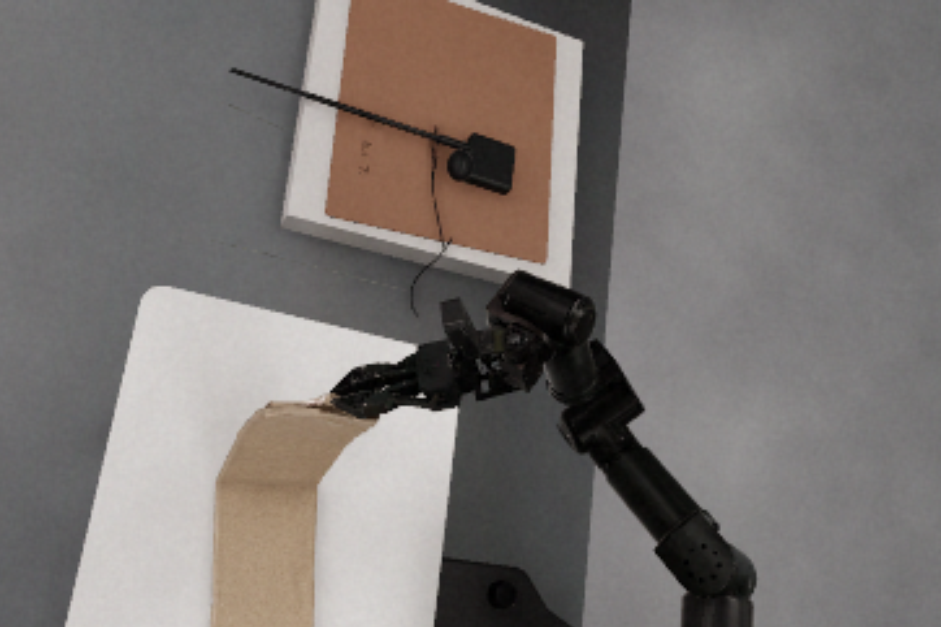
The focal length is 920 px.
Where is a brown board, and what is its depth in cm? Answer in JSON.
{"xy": [469, 61], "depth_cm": 282.4}
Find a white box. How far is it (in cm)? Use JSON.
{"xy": [497, 271], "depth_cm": 271.2}
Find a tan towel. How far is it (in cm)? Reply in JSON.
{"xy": [250, 521], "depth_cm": 155.6}
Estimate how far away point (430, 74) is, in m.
2.75
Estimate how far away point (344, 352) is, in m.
1.71
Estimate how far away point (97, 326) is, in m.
2.30
